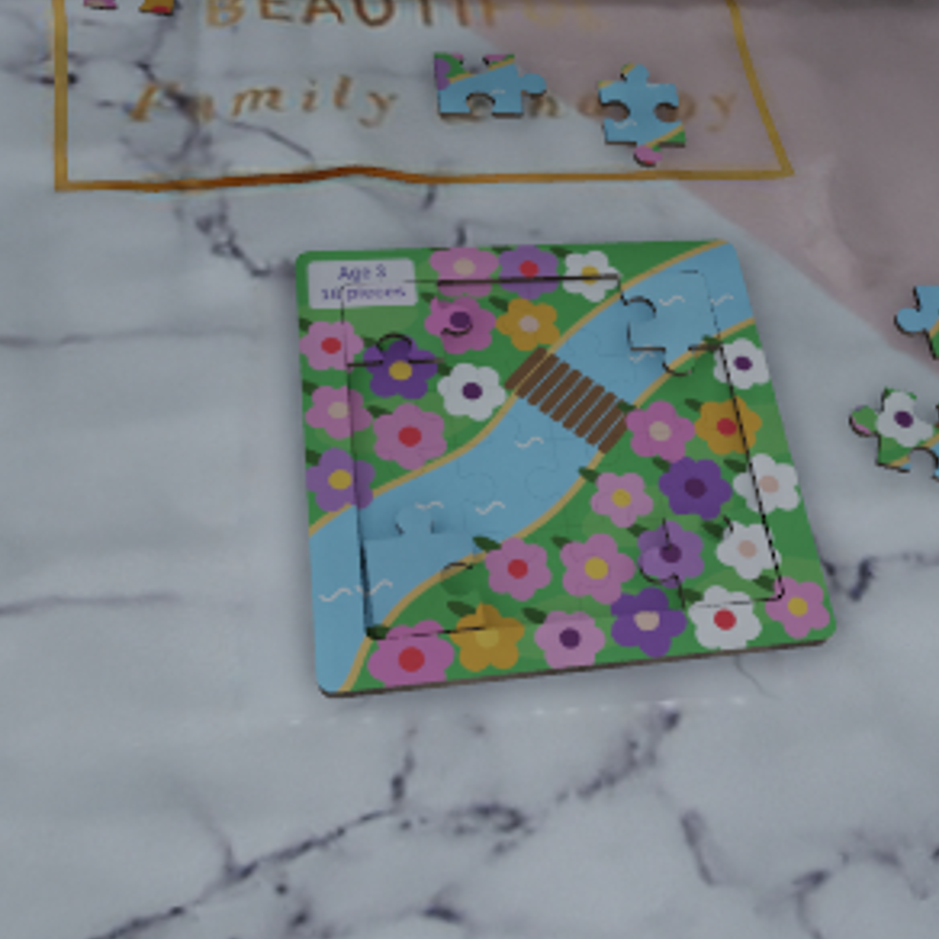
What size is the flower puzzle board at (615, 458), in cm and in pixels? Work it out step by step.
True size ~ 14.8 cm
Edges: (305, 475), (790, 450)
Size in the image = sqrt((790 - 305)**2 + (475 - 450)**2) = 486 px
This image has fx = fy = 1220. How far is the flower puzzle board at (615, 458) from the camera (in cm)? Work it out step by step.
Depth = focal length * true size / size in the image = 1220 * 14.8 / 486 = 37.2 cm
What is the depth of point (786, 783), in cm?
33.8
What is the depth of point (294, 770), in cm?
31.8
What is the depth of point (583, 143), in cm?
44.6
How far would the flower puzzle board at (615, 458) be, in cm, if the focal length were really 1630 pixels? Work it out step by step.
Depth = focal length * true size / size in the image = 1630 * 14.8 / 486 = 49.6 cm
